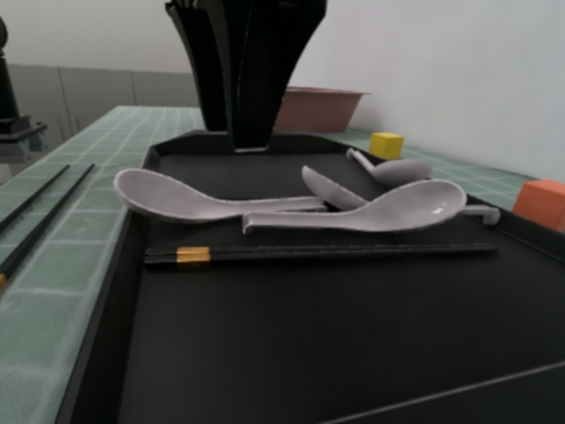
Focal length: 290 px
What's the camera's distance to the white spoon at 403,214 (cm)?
23.2
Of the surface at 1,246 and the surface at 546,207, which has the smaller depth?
surface at 1,246
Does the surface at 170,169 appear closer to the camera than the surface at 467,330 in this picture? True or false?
false
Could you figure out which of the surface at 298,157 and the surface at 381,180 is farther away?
surface at 298,157
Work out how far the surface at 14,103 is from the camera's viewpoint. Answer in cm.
39.2
